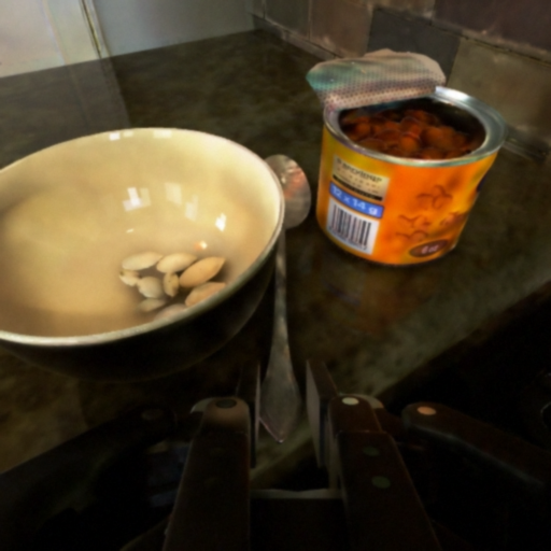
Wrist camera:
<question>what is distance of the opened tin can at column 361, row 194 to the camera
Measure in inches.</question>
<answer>Around 7.0 inches.</answer>
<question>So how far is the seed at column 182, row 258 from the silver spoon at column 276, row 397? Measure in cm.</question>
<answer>Around 8.0 centimeters.</answer>
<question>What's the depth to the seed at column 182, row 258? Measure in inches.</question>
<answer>Around 7.2 inches.</answer>
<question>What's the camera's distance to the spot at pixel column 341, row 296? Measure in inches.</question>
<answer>Around 7.4 inches.</answer>
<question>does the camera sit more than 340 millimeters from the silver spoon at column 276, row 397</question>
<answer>No.</answer>
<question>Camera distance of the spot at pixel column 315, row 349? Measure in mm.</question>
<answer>Around 168 millimeters.</answer>
